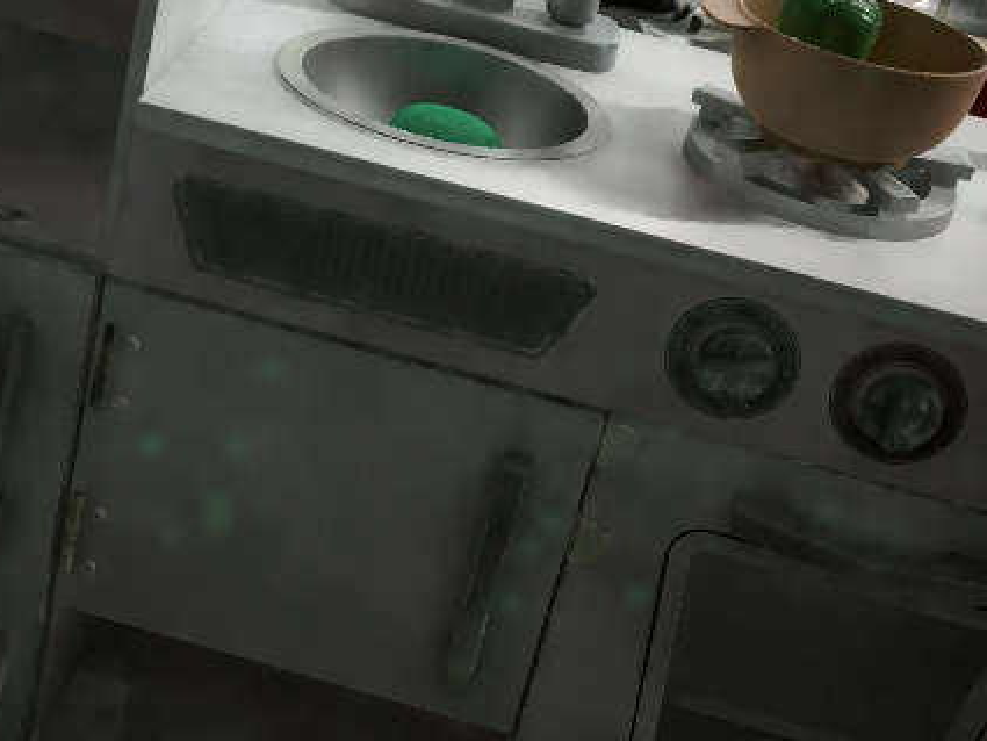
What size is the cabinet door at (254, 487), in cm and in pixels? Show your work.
Actual size ≈ 23.7 cm
Edges: (79, 440), (557, 571)
Size in the image = √((557 - 79)² + (571 - 440)²) = 496 px
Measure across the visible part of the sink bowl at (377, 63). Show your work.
Actual size ≈ 16.6 cm
Edges: (276, 59), (610, 126)
Size in the image = √((610 - 276)² + (126 - 59)²) = 341 px
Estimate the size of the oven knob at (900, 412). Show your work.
Actual size ≈ 3.3 cm
Edges: (861, 412), (939, 412)
Size in the image = 939 - 861 = 78 px
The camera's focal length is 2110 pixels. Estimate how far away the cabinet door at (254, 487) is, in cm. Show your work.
Distance from the camera = focal length · actual size / size in the image = 2110 · 23.7 / 496 = 100.8 cm
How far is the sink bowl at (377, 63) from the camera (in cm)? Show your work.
Distance from the camera = focal length · actual size / size in the image = 2110 · 16.6 / 341 = 102.7 cm
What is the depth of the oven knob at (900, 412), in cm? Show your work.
Distance from the camera = focal length · actual size / size in the image = 2110 · 3.3 / 78 = 89.3 cm
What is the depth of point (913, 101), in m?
0.937
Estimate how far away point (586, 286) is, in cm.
93.4
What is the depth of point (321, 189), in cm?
94.5
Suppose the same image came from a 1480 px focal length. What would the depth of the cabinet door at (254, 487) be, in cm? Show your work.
Distance from the camera = focal length · actual size / size in the image = 1480 · 23.7 / 496 = 70.7 cm
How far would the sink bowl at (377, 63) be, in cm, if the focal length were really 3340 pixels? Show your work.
Distance from the camera = focal length · actual size / size in the image = 3340 · 16.6 / 341 = 162.6 cm
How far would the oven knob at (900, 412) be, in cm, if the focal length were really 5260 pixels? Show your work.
Distance from the camera = focal length · actual size / size in the image = 5260 · 3.3 / 78 = 222.5 cm
